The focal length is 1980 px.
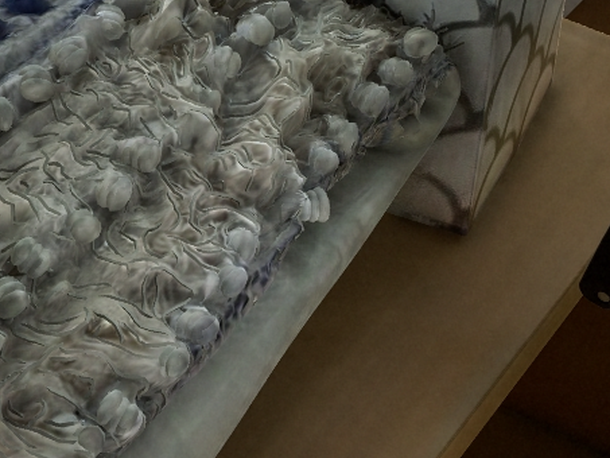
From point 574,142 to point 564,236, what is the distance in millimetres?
58

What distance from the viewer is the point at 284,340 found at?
2.144ft

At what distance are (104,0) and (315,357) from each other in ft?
0.510

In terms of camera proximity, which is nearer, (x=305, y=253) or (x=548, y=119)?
(x=305, y=253)

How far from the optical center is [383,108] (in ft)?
2.257

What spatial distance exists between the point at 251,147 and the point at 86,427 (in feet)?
0.409

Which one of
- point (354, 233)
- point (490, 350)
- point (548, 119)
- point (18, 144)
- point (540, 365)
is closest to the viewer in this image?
point (18, 144)

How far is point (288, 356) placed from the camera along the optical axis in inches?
29.00

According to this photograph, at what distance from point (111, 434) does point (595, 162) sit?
30.9 cm

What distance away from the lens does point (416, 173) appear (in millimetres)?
774

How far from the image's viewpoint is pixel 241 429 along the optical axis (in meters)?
0.710

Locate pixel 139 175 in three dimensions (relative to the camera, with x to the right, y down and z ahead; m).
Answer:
(-0.053, -0.017, 0.636)

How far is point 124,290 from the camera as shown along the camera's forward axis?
24.00 inches

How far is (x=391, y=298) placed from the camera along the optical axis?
760 millimetres

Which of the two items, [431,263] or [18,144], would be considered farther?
[431,263]

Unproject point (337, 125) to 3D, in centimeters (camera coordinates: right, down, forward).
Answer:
(1.1, -3.5, 67.8)

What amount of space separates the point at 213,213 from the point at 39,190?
0.195 ft

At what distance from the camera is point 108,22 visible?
0.667 metres

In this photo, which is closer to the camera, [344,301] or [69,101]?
[69,101]

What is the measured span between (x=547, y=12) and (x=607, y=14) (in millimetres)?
1387

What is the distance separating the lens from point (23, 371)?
58.0 centimetres

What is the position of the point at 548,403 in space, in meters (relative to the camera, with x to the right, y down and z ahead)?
(0.124, 0.089, 1.002)

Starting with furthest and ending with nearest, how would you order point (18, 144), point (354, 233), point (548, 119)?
point (548, 119), point (354, 233), point (18, 144)
